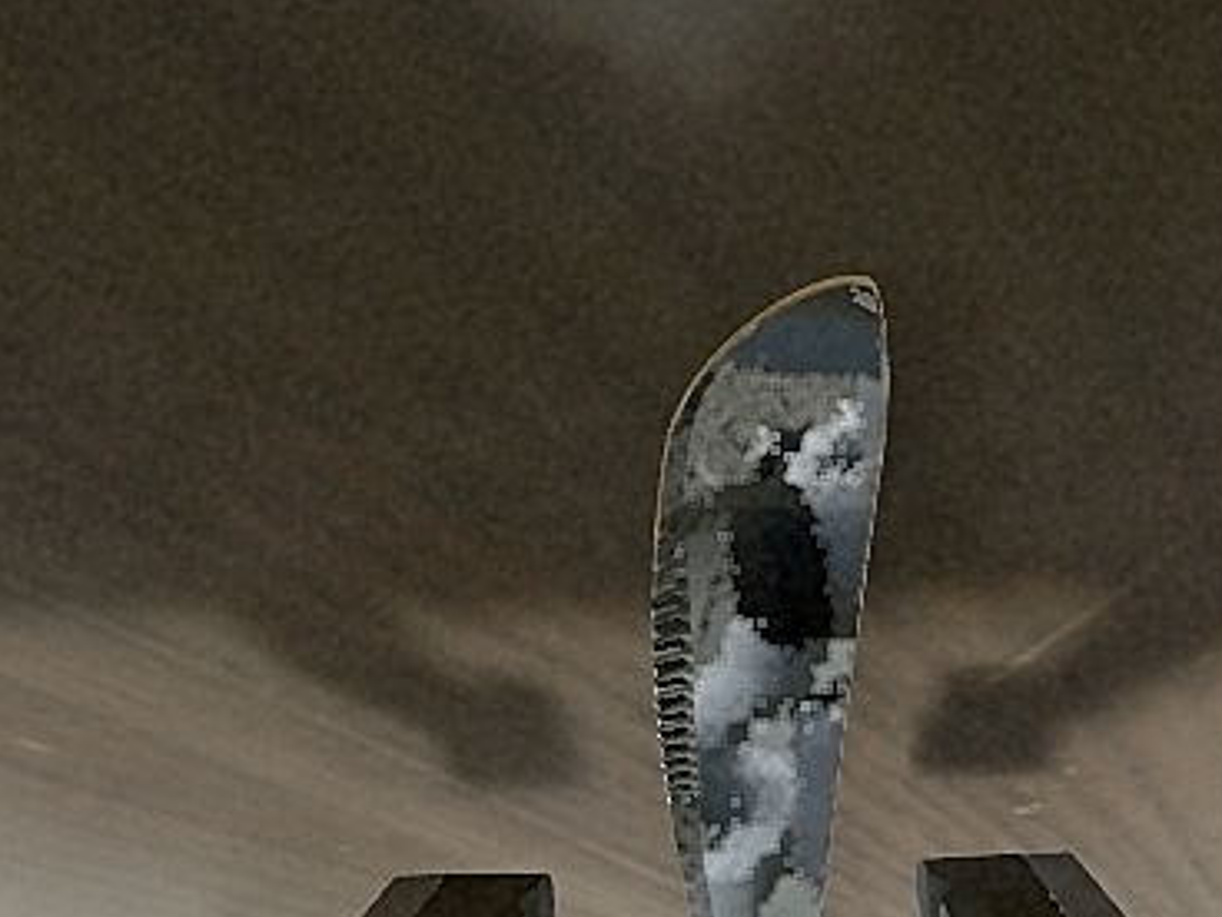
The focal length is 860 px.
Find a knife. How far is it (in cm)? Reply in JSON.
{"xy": [768, 460], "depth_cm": 5.8}
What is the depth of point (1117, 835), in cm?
11.3
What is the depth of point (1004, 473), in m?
0.063
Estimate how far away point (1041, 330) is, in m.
0.054
